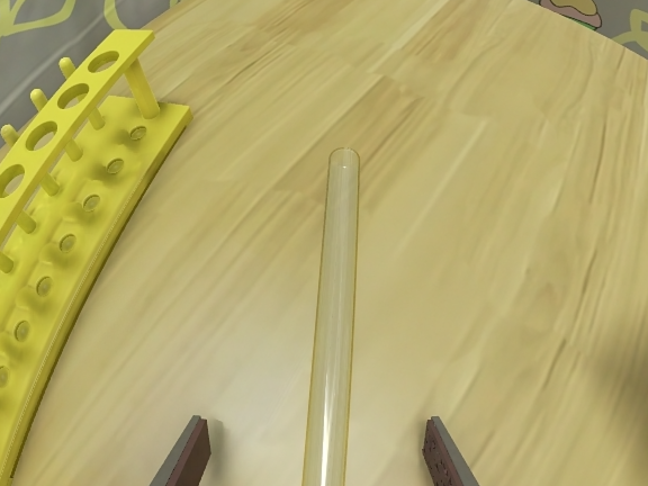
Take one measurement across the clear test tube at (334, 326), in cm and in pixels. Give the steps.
Actual size ≈ 1.9 cm
Opposite edges: (315, 326), (354, 328)
Size in the image = sqrt((354 - 315)^2 + (328 - 326)^2) = 39 px
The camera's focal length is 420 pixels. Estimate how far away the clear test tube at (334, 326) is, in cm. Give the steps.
Depth = focal length * actual size / size in the image = 420 * 1.9 / 39 = 20.5 cm
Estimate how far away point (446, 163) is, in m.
0.265
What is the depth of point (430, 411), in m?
0.191
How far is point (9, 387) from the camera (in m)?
0.188
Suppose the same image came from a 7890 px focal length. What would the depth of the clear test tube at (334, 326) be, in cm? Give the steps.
Depth = focal length * actual size / size in the image = 7890 * 1.9 / 39 = 384.4 cm
